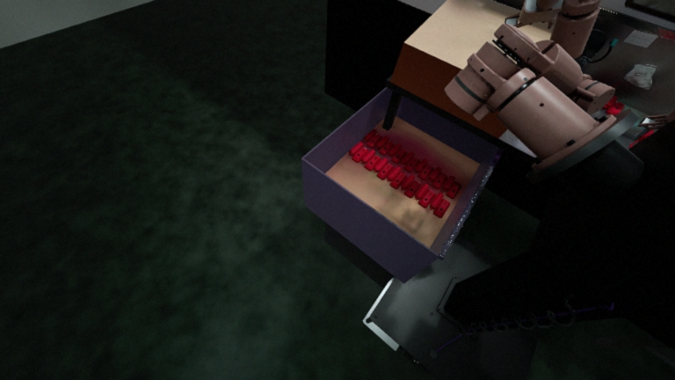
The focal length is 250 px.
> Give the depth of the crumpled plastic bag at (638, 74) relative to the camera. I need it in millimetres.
about 948 mm
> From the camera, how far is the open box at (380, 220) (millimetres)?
about 810 mm
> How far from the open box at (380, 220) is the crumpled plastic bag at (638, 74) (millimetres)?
about 1134 mm
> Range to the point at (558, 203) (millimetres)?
about 551 mm
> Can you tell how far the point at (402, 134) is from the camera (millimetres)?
about 1281 mm
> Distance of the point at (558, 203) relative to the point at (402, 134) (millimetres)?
about 808 mm
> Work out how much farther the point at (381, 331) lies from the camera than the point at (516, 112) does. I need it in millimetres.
about 673 mm
